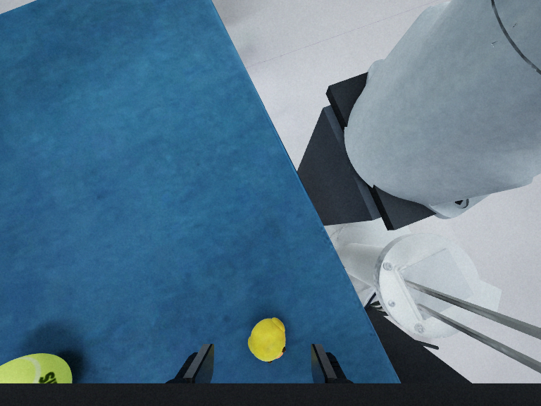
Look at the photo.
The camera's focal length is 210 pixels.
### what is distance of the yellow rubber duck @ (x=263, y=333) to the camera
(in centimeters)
18.1

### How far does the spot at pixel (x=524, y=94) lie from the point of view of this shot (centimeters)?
9.4

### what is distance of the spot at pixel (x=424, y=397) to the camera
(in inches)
0.6

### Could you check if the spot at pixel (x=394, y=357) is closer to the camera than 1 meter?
yes

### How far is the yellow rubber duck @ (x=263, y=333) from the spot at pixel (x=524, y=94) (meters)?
0.220

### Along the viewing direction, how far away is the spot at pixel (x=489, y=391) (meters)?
0.014

